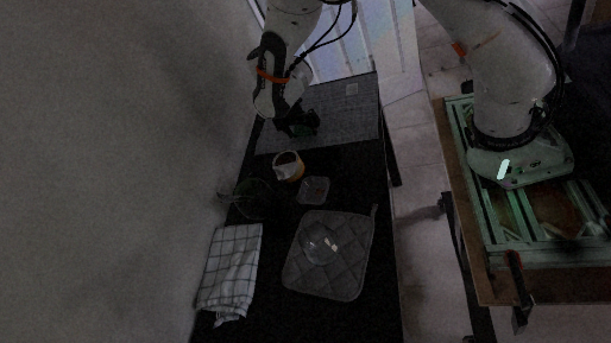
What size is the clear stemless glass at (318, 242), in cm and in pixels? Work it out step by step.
Physical size ≈ 10.6 cm
Opposite edges: (301, 226), (335, 259)
Size in the image = √((335 − 301)² + (259 − 226)²) = 47 px
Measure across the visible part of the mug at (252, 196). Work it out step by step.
Physical size ≈ 12.8 cm
Opposite edges: (239, 182), (270, 214)
Size in the image = √((270 − 239)² + (214 − 182)²) = 45 px
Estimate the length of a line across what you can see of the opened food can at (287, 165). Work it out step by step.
Physical size ≈ 10.6 cm
Opposite edges: (280, 152), (295, 181)
Size in the image = √((295 − 280)² + (181 − 152)²) = 33 px
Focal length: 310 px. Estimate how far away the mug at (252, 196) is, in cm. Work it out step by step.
Distance = focal length × physical size / size in the image = 310 × 12.8 / 45 = 88.2 cm
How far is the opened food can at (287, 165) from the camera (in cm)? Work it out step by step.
Distance = focal length × physical size / size in the image = 310 × 10.6 / 33 = 99.6 cm
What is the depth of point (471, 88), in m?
0.946
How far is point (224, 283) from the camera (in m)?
0.778
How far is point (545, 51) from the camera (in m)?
0.460
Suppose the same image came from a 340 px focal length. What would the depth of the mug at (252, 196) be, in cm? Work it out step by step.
Distance = focal length × physical size / size in the image = 340 × 12.8 / 45 = 96.7 cm
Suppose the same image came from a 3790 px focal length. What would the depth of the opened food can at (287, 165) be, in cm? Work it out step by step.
Distance = focal length × physical size / size in the image = 3790 × 10.6 / 33 = 1217.4 cm
